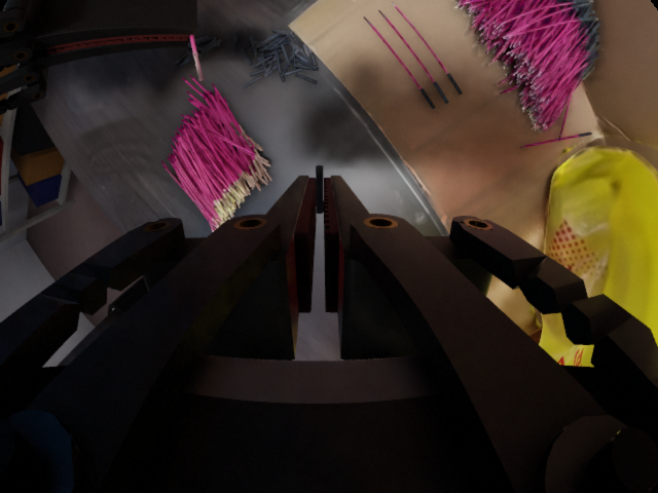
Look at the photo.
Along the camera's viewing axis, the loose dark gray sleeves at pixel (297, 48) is 19.0 cm out.
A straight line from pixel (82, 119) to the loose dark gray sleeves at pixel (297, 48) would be 29.9 cm long.
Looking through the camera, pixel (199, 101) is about 22.1 cm away.
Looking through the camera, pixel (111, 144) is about 24.7 cm away.
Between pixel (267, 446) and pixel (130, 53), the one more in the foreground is pixel (267, 446).
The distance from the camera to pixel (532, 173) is 20.5 cm.
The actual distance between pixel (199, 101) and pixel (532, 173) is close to 31.9 cm.
